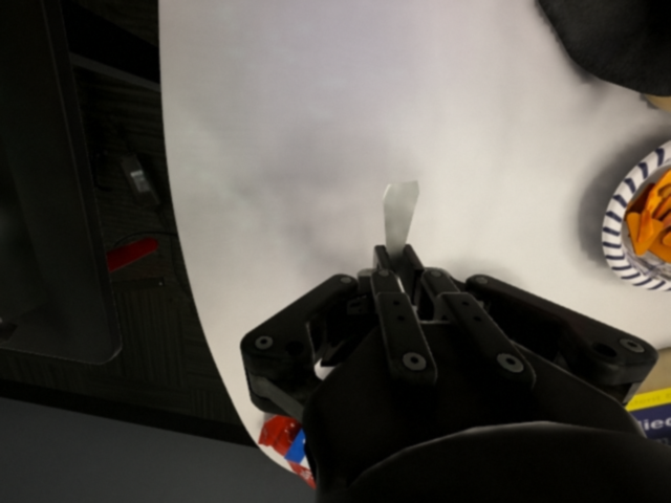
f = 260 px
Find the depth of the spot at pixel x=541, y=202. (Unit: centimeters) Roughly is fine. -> approx. 26 centimeters
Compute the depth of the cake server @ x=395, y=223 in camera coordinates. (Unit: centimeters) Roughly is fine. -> approx. 15 centimeters
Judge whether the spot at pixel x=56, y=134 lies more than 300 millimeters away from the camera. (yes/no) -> no
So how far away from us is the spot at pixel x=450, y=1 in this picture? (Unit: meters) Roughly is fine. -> approx. 0.21 meters
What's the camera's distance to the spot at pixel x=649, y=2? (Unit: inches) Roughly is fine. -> approx. 7 inches
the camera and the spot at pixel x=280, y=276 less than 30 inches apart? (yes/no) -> yes
